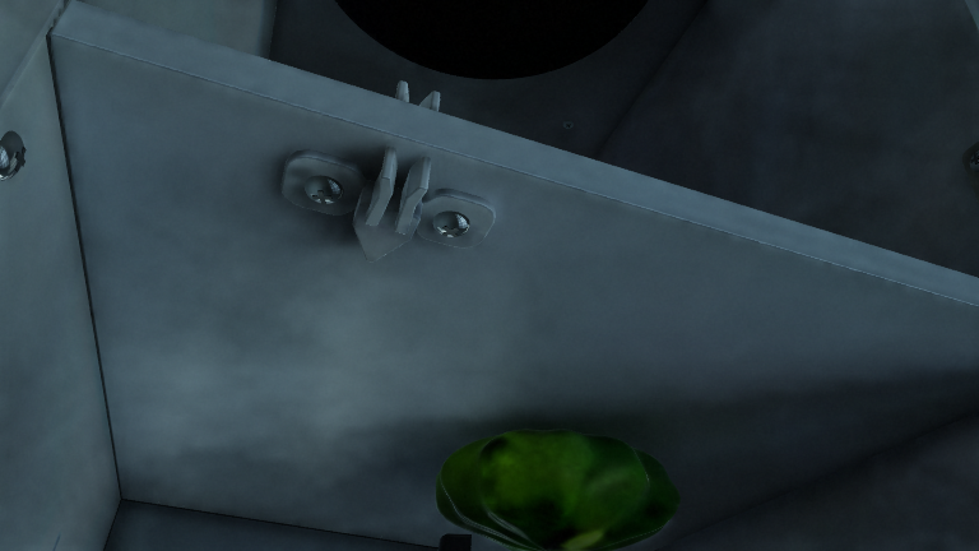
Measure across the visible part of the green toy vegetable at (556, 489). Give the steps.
Real span ≈ 7.4 cm
Opposite edges: (435, 489), (677, 489)
Apparent span = 677 − 435 = 242 px
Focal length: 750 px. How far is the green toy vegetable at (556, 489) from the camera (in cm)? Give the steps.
Distance from the camera = focal length × real span / apparent span = 750 × 7.4 / 242 = 22.9 cm
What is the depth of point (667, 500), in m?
0.22
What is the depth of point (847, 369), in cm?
19.6
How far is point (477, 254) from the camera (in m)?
0.16
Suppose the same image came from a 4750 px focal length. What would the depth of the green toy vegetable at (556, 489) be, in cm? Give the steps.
Distance from the camera = focal length × real span / apparent span = 4750 × 7.4 / 242 = 145.2 cm
